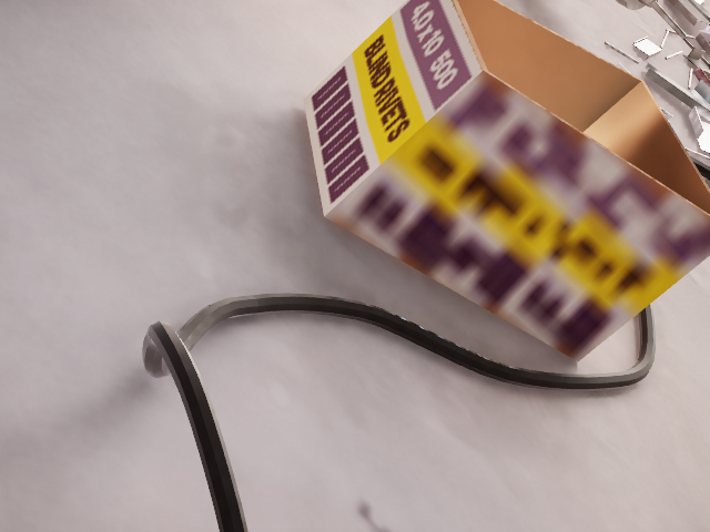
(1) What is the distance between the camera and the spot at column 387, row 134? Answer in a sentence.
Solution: The range from the camera to the spot at column 387, row 134 is 703 mm.
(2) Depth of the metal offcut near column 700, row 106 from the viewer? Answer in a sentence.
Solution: Measured from the camera, the metal offcut near column 700, row 106 is 1080 mm away.
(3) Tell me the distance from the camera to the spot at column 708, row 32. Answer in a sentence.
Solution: The camera is separated from the spot at column 708, row 32 by 1195 mm.
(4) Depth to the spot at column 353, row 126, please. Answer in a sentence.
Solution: The spot at column 353, row 126 has a depth from the camera of 724 mm.
